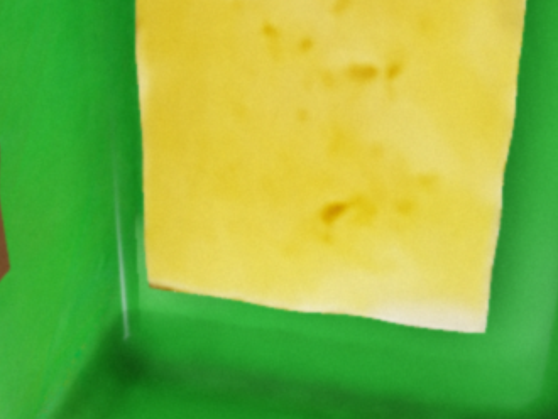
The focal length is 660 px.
**Question:** Can you tell how much farther the camera is from point (156, 304) than from point (87, 41)?
**Answer:** 3.0 centimeters.

**Question:** Who's farther from the camera here, point (237, 225) or point (107, 186)?
**Answer:** Point (107, 186).

**Question:** Depth ordering question: point (146, 78) in front of point (235, 352) relative to the camera?
**Answer:** Yes.

